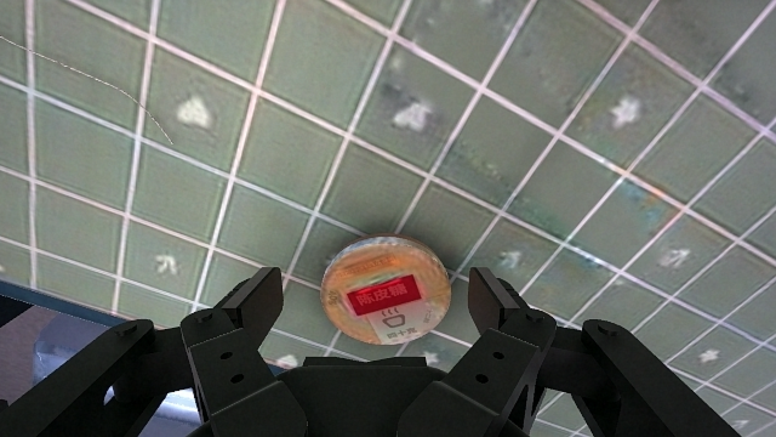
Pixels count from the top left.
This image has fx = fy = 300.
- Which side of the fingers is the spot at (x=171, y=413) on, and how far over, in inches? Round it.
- Left: 9 in
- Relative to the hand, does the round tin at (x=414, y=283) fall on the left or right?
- Right
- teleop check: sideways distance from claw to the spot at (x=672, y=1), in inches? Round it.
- Right: 5 in
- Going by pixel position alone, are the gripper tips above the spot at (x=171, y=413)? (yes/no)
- Yes
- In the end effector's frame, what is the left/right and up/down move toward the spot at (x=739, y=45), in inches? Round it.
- Right: 7 in / up: 4 in
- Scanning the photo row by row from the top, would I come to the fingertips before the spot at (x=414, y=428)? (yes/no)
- Yes
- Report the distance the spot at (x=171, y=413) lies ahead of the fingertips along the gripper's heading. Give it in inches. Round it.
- 5 in
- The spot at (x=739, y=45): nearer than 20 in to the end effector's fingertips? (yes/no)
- Yes
